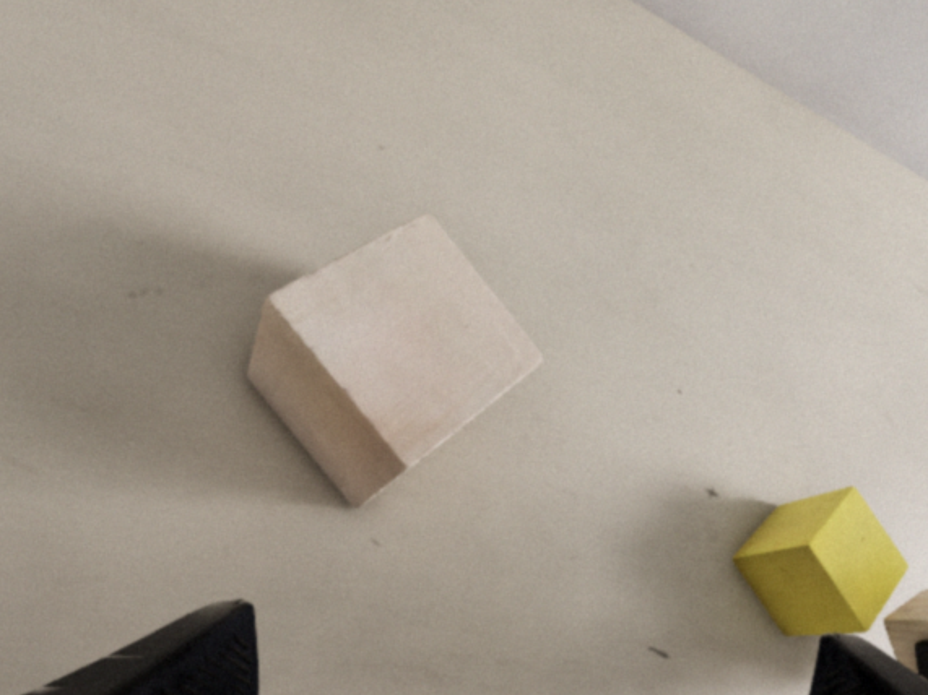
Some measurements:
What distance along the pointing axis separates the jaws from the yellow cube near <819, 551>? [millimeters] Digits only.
228
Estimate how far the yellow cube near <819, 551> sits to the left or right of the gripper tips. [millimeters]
right by 147
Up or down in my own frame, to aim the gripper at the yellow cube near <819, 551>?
down
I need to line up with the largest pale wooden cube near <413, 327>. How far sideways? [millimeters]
left by 52
